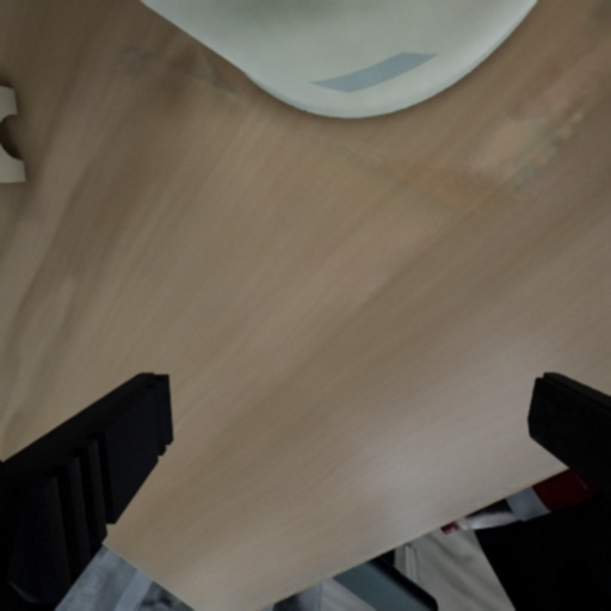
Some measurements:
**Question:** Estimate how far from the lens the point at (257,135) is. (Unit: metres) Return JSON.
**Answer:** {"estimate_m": 0.203}

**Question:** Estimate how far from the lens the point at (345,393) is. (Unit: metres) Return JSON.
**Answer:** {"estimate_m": 0.262}

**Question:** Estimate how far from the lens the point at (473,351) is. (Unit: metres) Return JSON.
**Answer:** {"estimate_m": 0.227}

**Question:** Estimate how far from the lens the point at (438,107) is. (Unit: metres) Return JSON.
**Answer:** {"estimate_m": 0.179}

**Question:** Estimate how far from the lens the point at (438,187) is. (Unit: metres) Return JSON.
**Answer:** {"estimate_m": 0.193}

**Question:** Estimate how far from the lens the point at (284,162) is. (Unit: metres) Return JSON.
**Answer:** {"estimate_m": 0.206}

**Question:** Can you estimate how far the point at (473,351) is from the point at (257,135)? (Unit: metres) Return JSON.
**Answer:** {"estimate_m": 0.199}

